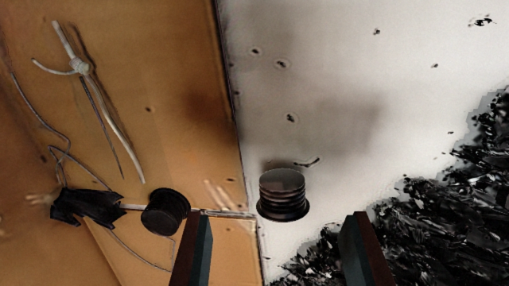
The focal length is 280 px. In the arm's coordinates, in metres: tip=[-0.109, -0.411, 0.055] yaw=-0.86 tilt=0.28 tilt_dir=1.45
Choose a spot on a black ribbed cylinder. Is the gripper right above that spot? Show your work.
Black ribbed cylinder: at (287, 206)
Going straight down, the gripper lands at: (292, 120)
Gap right in the image ≈ 0.002 m
Gap up in the image ≈ -0.047 m
Image right, in the arm's axes = (cos(yaw), sin(yaw)) = (cos(-0.86), sin(-0.86)) = (0.652, -0.758)
Image up, in the arm's axes = (-sin(yaw), cos(yaw)) = (0.758, 0.652)
Move = gap right × image right + gap up × image up = 0.002 × (0.652, -0.758) + (-0.047) × (0.758, 0.652) = (-0.034, -0.032) m
New position = tip + move = (-0.109, -0.411) + (-0.034, -0.032) = (-0.143, -0.443) m
Distance to move = √((-0.034)² + (-0.032)²) = 0.047 m
Lined up (within 0.02 m)? 0.047 ≥ 0.02, so no
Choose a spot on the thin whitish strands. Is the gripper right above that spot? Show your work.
Thin whitish strands: at (76, 63)
Going straight down, the gripper lands at: (292, 120)
Gap right in the image ≈ -0.141 m
Gap up in the image ≈ 0.033 m
Image right, in the arm's axes = (cos(yaw), sin(yaw)) = (cos(-0.86), sin(-0.86)) = (0.652, -0.758)
Image up, in the arm's axes = (-sin(yaw), cos(yaw)) = (0.758, 0.652)
Move = gap right × image right + gap up × image up = -0.141 × (0.652, -0.758) + 0.033 × (0.758, 0.652) = (-0.067, 0.128) m
New position = tip + move = (-0.109, -0.411) + (-0.067, 0.128) = (-0.176, -0.283) m
Distance to move = √((-0.067)² + 0.128²) = 0.144 m
Lined up (within 0.02 m)? 0.144 ≥ 0.02, so no
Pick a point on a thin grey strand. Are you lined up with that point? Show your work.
Thin grey strand: at (66, 158)
Going straight down, the gripper lands at: (292, 120)
Gap right in the image ≈ -0.189 m
Gap up in the image ≈ -0.054 m
Image right, in the arm's axes = (cos(yaw), sin(yaw)) = (cos(-0.86), sin(-0.86)) = (0.652, -0.758)
Image up, in the arm's axes = (-sin(yaw), cos(yaw)) = (0.758, 0.652)
Move = gap right × image right + gap up × image up = -0.189 × (0.652, -0.758) + (-0.054) × (0.758, 0.652) = (-0.164, 0.108) m
New position = tip + move = (-0.109, -0.411) + (-0.164, 0.108) = (-0.273, -0.303) m
Distance to move = √((-0.164)² + 0.108²) = 0.196 m
Lined up (within 0.02 m)? 0.196 ≥ 0.02, so no
